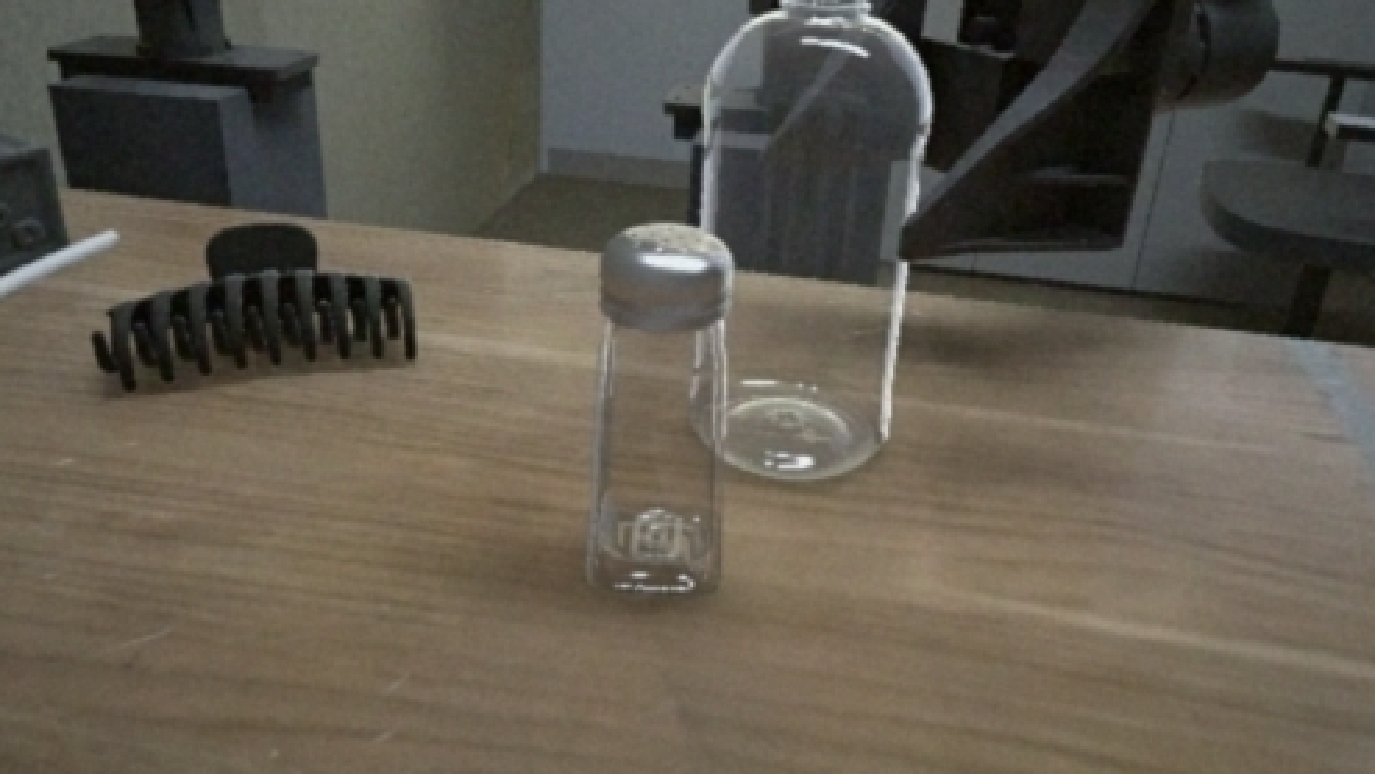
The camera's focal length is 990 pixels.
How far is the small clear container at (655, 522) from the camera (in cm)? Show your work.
True size ≈ 3.4 cm
Edges: (593, 453), (723, 460)
Apparent size = √((723 − 593)² + (460 − 453)²) = 130 px
Distance from the camera = focal length × true size ÷ apparent size = 990 × 3.4 ÷ 130 = 25.9 cm
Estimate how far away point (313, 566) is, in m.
0.28
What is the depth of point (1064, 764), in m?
0.23
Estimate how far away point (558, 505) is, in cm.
31.0
